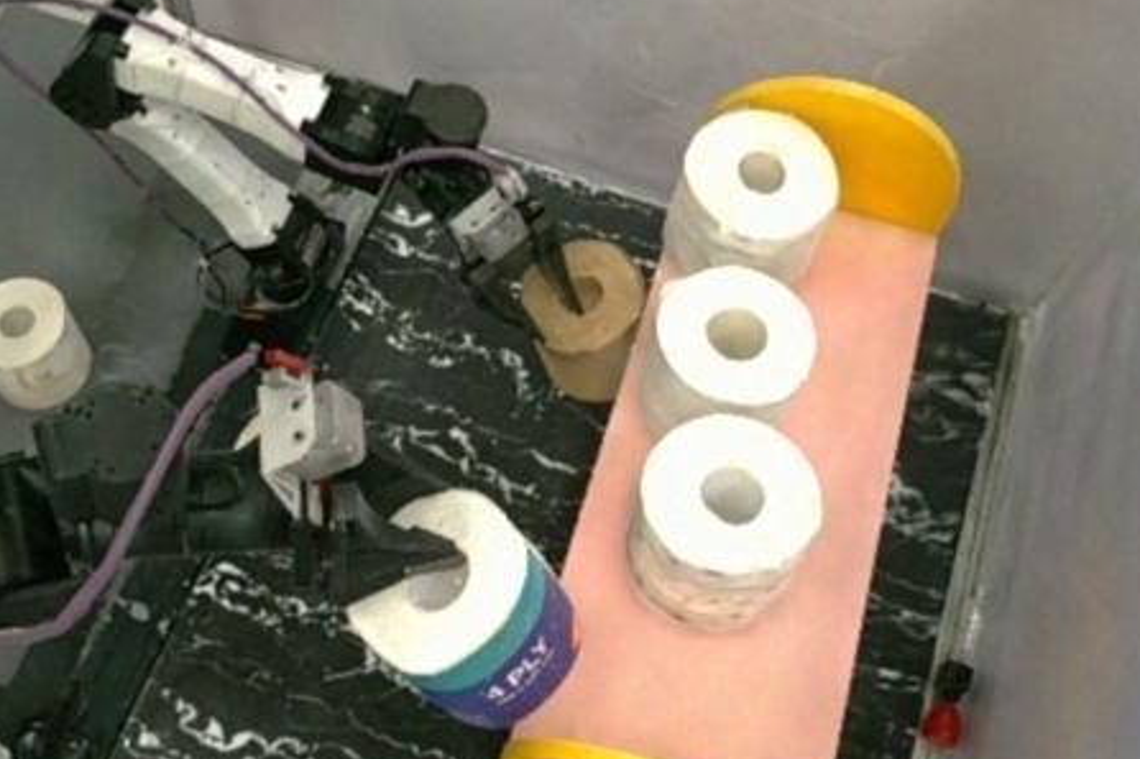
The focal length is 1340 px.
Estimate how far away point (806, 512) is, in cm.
83.4
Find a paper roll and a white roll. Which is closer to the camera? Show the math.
Paper roll: at (476, 601), depth ≈ 75.4 cm
White roll: at (26, 333), depth ≈ 136.0 cm
Compare the depths: 75.4 < 136.0
Answer: paper roll
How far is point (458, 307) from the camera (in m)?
1.487
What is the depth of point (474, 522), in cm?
78.1
